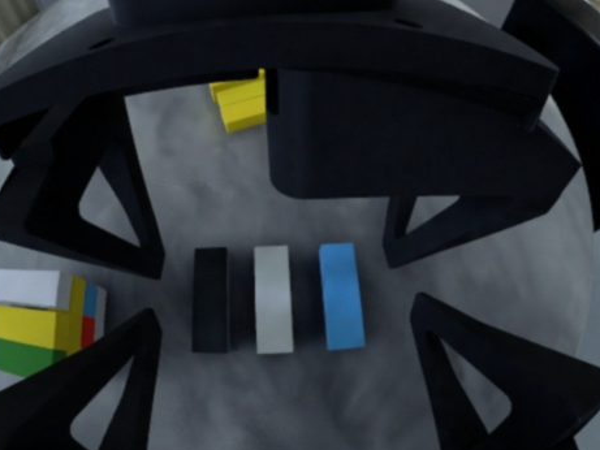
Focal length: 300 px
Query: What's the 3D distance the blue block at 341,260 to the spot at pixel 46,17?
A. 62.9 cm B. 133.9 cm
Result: A.
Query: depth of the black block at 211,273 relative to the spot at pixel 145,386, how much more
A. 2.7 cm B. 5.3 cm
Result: B.
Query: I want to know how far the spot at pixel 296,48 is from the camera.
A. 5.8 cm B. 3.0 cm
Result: B.
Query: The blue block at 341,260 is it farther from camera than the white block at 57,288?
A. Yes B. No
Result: A.
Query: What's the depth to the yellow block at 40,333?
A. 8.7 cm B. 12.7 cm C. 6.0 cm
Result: A.
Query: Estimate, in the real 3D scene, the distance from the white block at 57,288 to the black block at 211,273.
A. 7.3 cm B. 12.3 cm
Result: A.
